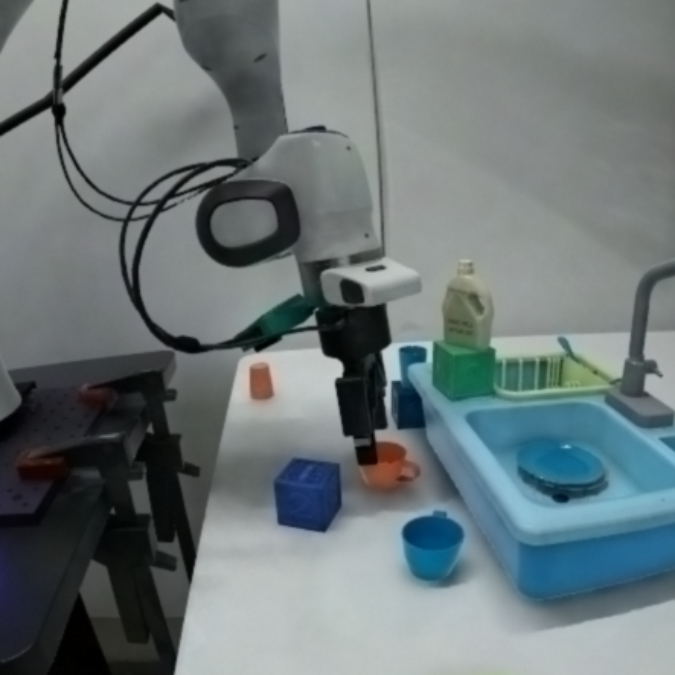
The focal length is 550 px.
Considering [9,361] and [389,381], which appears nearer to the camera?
[389,381]

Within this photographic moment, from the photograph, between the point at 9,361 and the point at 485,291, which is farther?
the point at 9,361

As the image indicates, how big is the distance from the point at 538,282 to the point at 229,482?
851 mm

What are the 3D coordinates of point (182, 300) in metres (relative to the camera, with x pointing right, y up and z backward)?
(-0.321, 0.080, -1.121)

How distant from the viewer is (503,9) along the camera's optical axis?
1.01 m

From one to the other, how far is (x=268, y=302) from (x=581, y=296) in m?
0.71

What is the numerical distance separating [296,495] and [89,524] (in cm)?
21.9

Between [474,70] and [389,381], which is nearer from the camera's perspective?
[389,381]

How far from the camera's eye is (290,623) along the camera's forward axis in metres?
0.40

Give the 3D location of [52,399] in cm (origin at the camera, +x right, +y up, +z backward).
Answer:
(-33.4, -6.7, -58.8)

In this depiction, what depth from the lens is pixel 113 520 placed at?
0.43 meters

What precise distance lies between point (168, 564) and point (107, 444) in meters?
0.12

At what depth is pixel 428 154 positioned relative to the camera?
3.573ft

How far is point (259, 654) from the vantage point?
0.37 meters

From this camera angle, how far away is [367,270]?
51.5 cm

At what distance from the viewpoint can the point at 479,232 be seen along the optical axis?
1142 millimetres

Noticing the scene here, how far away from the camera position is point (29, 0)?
0.43 metres
